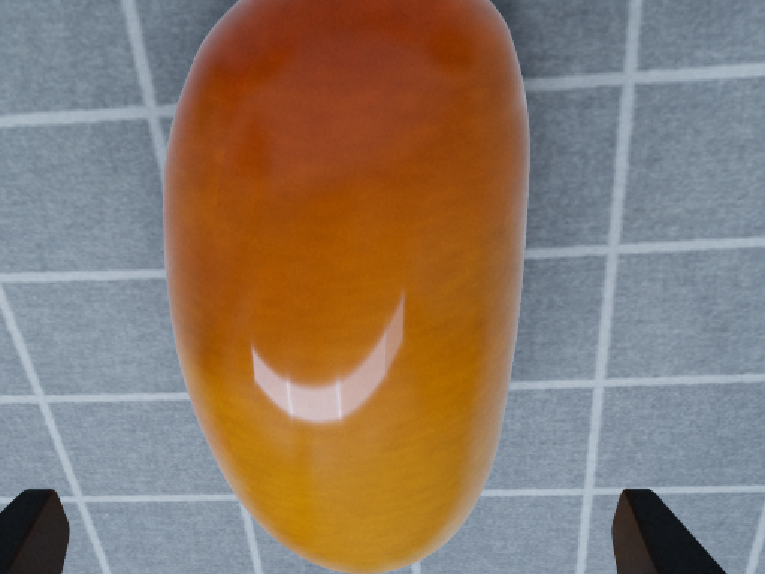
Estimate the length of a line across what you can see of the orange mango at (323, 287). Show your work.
Actual size ≈ 5.6 cm
Edge pixels: (167, 287), (521, 287)
Size in the image = 521 - 167 = 354 px
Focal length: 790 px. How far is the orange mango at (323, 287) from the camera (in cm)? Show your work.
Distance from the camera = focal length × actual size / size in the image = 790 × 5.6 / 354 = 12.5 cm
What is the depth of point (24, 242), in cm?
18.0
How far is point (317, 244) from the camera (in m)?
0.106
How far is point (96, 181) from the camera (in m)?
0.170
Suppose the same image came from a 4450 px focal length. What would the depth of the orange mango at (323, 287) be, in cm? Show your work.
Distance from the camera = focal length × actual size / size in the image = 4450 × 5.6 / 354 = 70.4 cm
